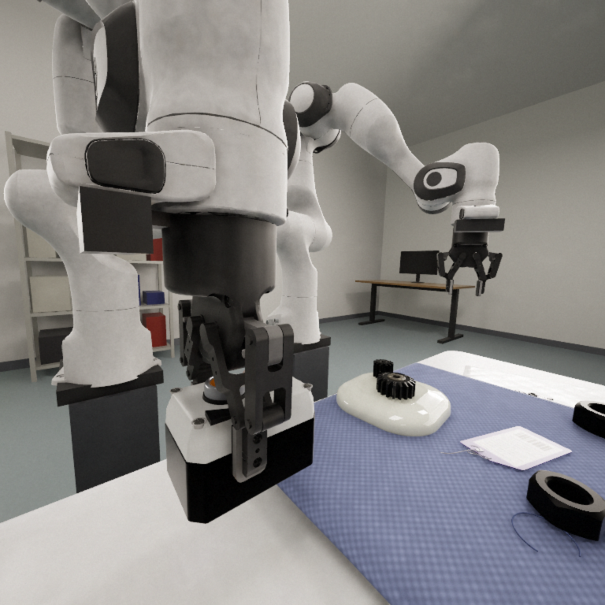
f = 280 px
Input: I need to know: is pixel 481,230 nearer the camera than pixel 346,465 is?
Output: No
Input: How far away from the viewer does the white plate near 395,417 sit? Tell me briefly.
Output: About 13.4 inches from the camera.
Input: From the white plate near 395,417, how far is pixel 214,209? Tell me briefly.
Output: roughly 12.4 inches
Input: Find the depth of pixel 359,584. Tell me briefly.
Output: 7.9 inches.
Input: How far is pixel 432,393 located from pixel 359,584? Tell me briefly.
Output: ~10.0 inches
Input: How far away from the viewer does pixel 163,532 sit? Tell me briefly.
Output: 9.3 inches or so.
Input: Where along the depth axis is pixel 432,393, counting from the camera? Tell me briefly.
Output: Maybe 15.6 inches.
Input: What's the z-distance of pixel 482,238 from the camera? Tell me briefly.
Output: The camera is 25.0 inches from pixel 482,238.
